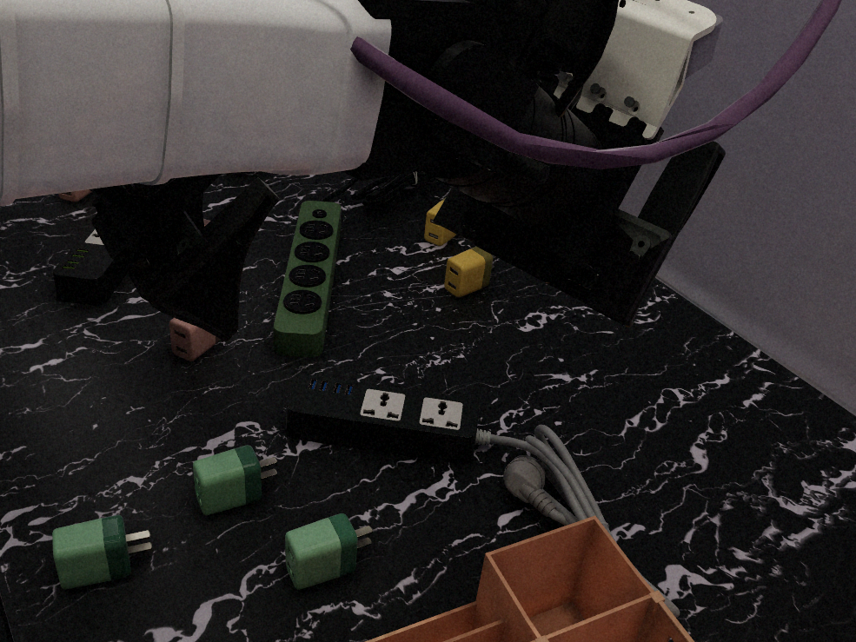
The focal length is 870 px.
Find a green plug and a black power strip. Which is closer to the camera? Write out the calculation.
Green plug: pixel (311, 552), depth ≈ 58.2 cm
Black power strip: pixel (321, 400), depth ≈ 71.6 cm
Comparison: 58.2 < 71.6
Closer to the camera: green plug
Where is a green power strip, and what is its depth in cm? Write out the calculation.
Position in the image: (310, 315)
Edges: (285, 275), (332, 282)
Span in the image = √((332 − 285)² + (282 − 275)²) = 48 px
Actual span ≈ 4.8 cm
Depth = focal length × actual span / span in the image = 870 × 4.8 / 48 = 87.0 cm
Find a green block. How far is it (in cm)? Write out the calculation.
Position in the image: (87, 552)
Edges: (96, 519), (109, 581)
Span in the image = √((109 − 96)² + (581 − 519)²) = 63 px
Actual span ≈ 4.4 cm
Depth = focal length × actual span / span in the image = 870 × 4.4 / 63 = 60.8 cm
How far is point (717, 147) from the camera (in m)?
0.42
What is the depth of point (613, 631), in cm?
51.9
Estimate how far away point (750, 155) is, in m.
0.85
